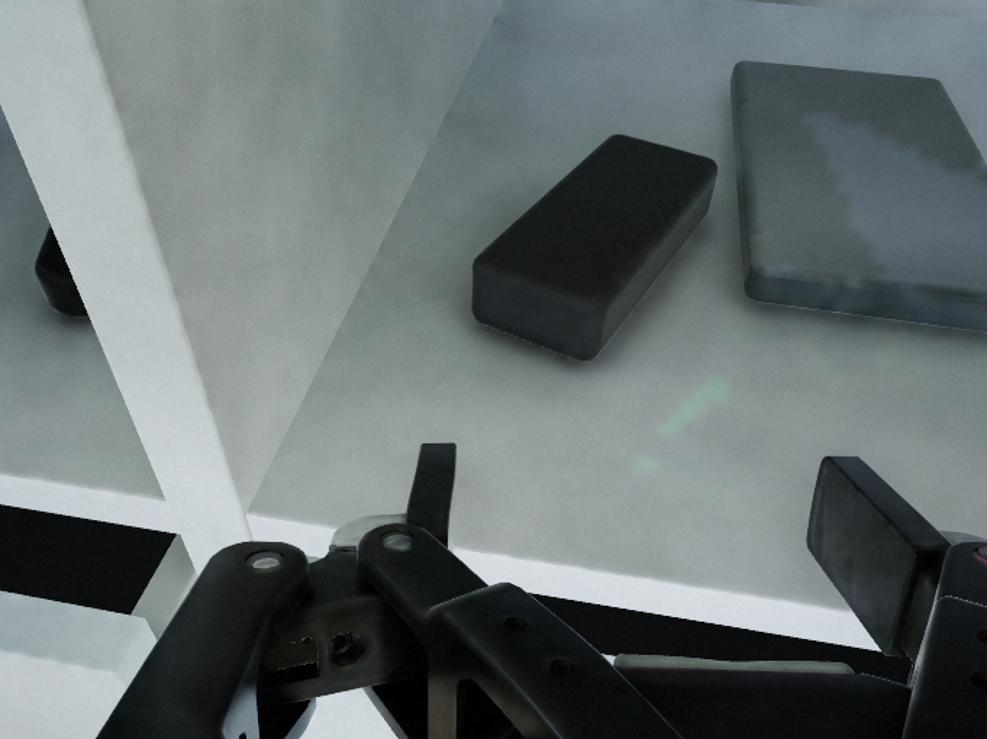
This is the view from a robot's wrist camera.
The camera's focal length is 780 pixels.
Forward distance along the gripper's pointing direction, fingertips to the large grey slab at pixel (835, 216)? 133 millimetres
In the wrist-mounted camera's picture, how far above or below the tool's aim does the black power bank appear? 37 millimetres up
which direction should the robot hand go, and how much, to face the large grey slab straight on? 93 millimetres right; 37 millimetres up
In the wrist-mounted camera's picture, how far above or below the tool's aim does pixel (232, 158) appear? 64 millimetres up
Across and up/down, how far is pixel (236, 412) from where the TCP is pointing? 89 millimetres left; 7 millimetres up
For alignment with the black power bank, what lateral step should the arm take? 5 millimetres left
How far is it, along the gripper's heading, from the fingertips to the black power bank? 99 millimetres
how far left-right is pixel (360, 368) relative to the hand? 70 millimetres left
